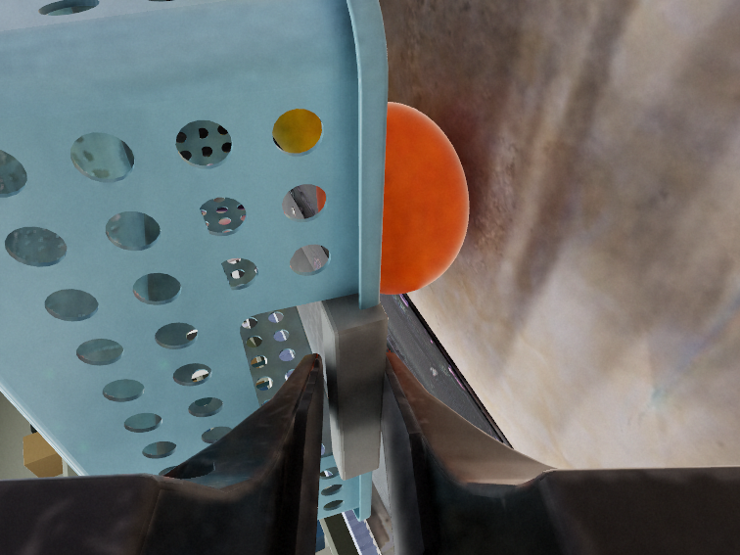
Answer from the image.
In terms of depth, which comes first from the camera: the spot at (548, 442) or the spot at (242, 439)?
The spot at (242, 439).

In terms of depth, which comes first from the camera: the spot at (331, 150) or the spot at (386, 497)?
The spot at (331, 150).

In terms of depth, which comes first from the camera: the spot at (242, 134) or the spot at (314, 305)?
The spot at (242, 134).

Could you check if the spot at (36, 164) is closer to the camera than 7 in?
Yes.

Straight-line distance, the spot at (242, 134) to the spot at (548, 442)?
8 in.

